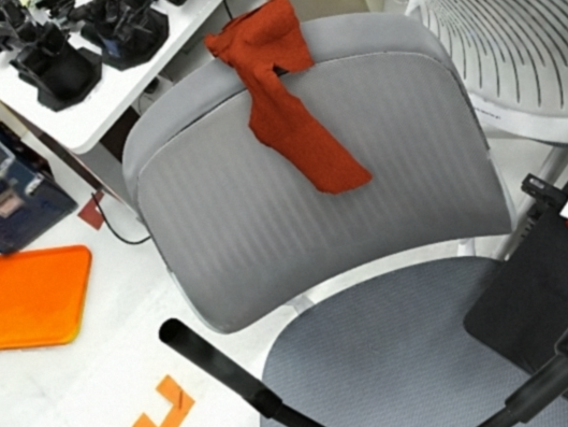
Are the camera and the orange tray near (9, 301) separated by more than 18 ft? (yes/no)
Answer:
no
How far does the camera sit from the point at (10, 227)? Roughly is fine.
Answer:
~8 ft
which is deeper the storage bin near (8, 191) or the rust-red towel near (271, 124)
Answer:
the storage bin
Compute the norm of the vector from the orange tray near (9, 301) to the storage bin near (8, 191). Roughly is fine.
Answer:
~1 ft
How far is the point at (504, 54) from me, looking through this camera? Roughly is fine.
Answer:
~4 ft
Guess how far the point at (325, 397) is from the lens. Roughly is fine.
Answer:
~4 ft
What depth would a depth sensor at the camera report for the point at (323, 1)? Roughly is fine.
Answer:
~7 ft
